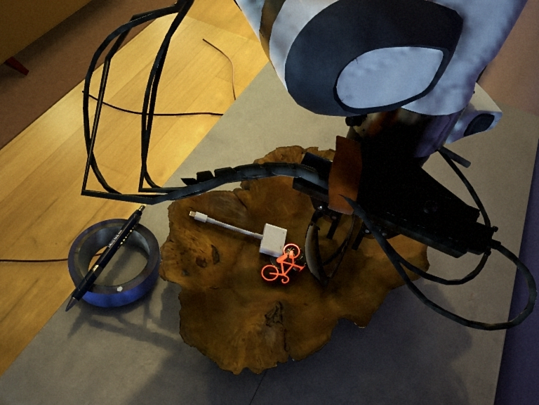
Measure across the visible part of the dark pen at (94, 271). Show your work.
Physical size ≈ 14.1 cm
Endpoints: (65, 311), (144, 206)
Size in the image = √((144 − 65)² + (311 − 206)²) = 131 px
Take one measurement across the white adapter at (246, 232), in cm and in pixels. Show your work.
Physical size ≈ 11.3 cm
Endpoints: (189, 215), (284, 244)
Size in the image = √((284 − 189)² + (244 − 215)²) = 99 px
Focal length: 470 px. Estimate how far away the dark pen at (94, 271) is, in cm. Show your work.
Distance from the camera = focal length × physical size / size in the image = 470 × 14.1 / 131 = 50.6 cm
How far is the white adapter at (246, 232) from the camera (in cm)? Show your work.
Distance from the camera = focal length × physical size / size in the image = 470 × 11.3 / 99 = 53.6 cm
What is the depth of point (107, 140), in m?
1.645
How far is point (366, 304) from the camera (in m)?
0.492
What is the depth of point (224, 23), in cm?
215.6
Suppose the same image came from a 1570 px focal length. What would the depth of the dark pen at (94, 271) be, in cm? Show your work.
Distance from the camera = focal length × physical size / size in the image = 1570 × 14.1 / 131 = 169.0 cm
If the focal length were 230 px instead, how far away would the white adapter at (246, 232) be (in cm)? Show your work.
Distance from the camera = focal length × physical size / size in the image = 230 × 11.3 / 99 = 26.3 cm
